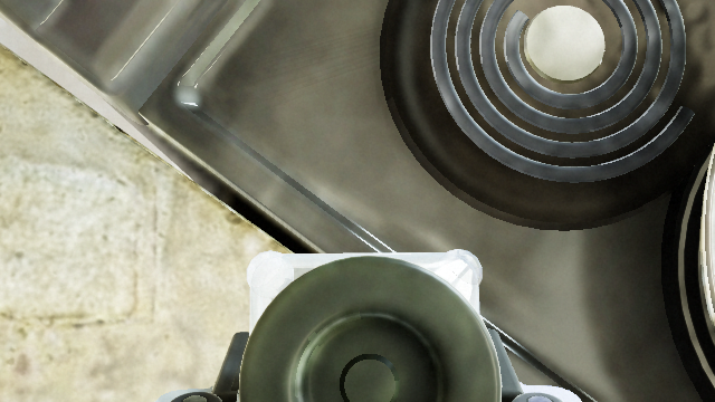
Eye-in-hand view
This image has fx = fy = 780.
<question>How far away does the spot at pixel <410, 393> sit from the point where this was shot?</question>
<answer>15.3 cm or so.</answer>
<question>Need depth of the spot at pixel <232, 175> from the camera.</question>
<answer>39.3 cm.</answer>
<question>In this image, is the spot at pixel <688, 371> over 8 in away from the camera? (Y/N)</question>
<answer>Y.</answer>
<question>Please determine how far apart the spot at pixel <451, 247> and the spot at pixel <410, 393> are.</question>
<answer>Just about 24.8 cm.</answer>
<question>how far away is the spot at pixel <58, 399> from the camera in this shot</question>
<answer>It's about 40.2 cm away.</answer>
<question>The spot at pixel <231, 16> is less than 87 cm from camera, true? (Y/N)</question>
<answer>Y.</answer>
